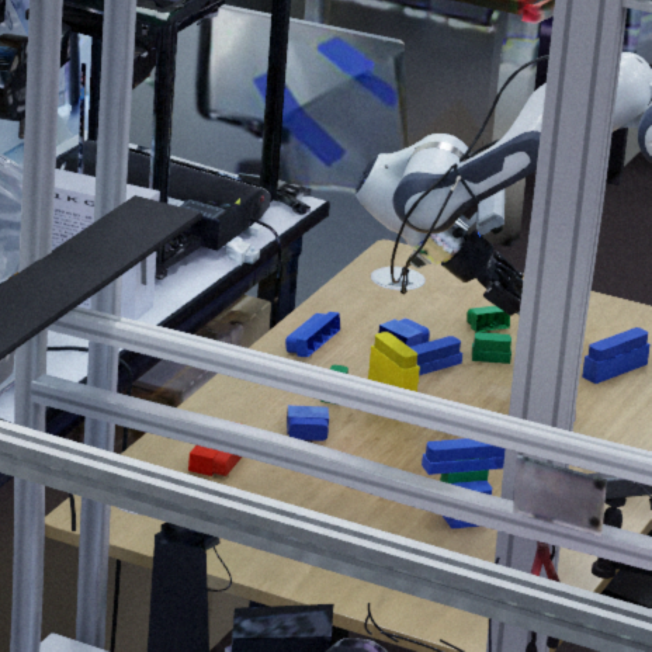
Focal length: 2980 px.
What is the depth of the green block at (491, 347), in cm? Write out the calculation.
Real size ~ 6.3 cm
Edge pixels: (472, 346), (511, 349)
Apparent size = sqrt((511 - 472)**2 + (349 - 346)**2) = 39 px
Depth = focal length * real size / apparent size = 2980 * 6.3 / 39 = 481.4 cm
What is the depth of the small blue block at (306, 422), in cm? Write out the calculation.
Real size ~ 6.4 cm
Edge pixels: (286, 422), (328, 424)
Apparent size = sqrt((328 - 286)**2 + (424 - 422)**2) = 42 px
Depth = focal length * real size / apparent size = 2980 * 6.4 / 42 = 454.1 cm
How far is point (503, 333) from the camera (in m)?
4.97
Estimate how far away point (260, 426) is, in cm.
461.6
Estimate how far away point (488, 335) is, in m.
4.87
